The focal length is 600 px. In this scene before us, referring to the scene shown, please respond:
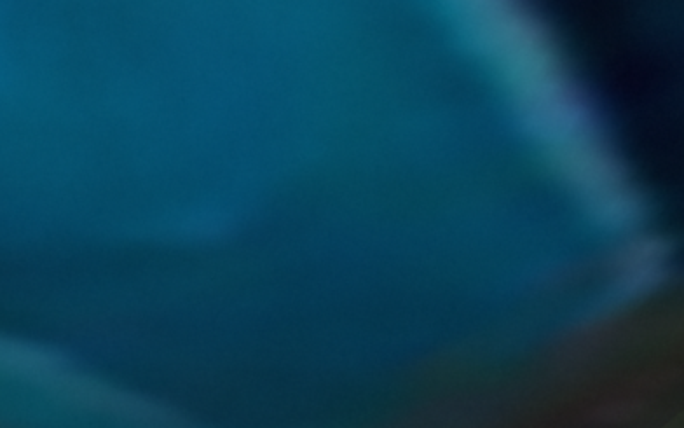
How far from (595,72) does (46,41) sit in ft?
0.12

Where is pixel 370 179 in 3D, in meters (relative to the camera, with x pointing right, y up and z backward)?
(0.002, 0.003, -0.049)

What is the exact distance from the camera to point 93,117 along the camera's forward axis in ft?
0.14

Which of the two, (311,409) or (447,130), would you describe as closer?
(447,130)

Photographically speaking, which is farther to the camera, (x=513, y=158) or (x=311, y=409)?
(x=311, y=409)

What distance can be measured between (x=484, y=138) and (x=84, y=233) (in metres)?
0.03

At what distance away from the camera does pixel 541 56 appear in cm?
4.4

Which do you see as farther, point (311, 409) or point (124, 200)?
point (311, 409)

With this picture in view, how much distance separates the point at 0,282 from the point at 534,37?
1.92 inches

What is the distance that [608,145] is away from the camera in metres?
0.05

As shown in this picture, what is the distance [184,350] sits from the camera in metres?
0.06

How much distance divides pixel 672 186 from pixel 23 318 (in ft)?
0.20

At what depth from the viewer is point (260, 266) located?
0.05m

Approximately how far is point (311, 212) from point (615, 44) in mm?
25

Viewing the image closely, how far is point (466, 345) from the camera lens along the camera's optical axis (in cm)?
6.3

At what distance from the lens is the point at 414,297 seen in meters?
0.06

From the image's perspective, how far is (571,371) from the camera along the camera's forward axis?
0.07m

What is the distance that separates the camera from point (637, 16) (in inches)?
1.66

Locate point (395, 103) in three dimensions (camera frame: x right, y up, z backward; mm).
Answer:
(4, 8, -45)

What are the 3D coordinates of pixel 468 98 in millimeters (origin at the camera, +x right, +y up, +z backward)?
(9, 8, -45)
